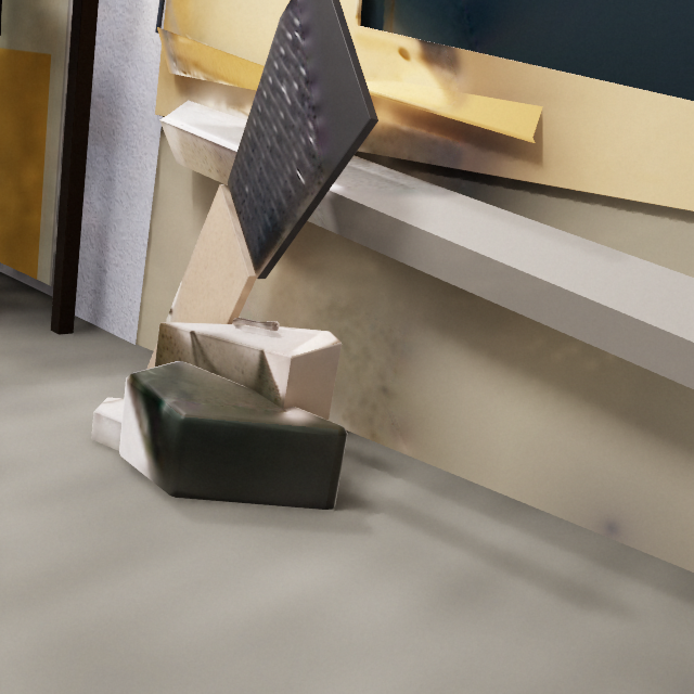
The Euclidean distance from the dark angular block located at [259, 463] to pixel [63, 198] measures 78 centimetres.
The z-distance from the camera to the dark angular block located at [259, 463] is 98 centimetres.
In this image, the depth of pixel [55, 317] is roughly 154 centimetres.
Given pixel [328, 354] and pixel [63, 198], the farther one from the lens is pixel [63, 198].
